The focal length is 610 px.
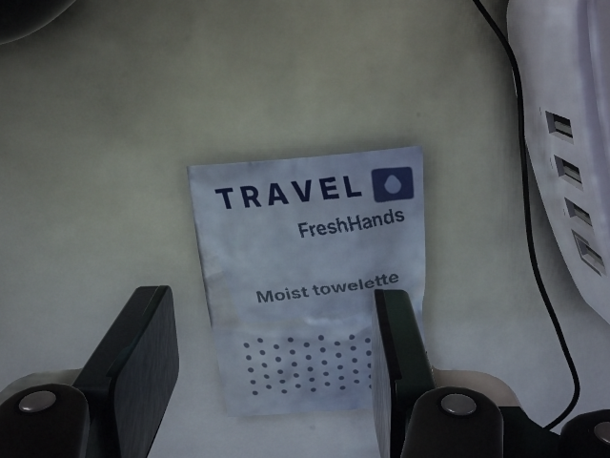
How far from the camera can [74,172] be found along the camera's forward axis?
0.513 ft

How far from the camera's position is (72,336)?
171 mm

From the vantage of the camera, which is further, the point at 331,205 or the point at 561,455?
the point at 331,205

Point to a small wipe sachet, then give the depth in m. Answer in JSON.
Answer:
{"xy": [314, 318], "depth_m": 0.164}

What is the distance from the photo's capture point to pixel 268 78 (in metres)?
0.149

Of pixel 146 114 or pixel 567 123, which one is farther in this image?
pixel 146 114

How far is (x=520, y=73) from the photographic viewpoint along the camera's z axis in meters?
0.139

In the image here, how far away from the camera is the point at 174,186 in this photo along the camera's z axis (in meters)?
0.157

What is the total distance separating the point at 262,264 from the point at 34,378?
0.071 meters

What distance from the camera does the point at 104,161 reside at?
0.510 feet

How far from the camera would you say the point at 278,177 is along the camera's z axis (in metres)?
0.154

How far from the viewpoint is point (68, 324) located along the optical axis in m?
0.170

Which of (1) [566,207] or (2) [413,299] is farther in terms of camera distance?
(2) [413,299]

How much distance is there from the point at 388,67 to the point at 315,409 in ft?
0.322

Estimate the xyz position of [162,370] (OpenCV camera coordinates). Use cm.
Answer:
(-2.7, 2.7, 11.7)

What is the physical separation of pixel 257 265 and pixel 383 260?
33mm

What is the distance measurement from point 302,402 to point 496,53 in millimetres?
108

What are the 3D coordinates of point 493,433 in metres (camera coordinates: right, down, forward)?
(0.023, 0.025, 0.075)
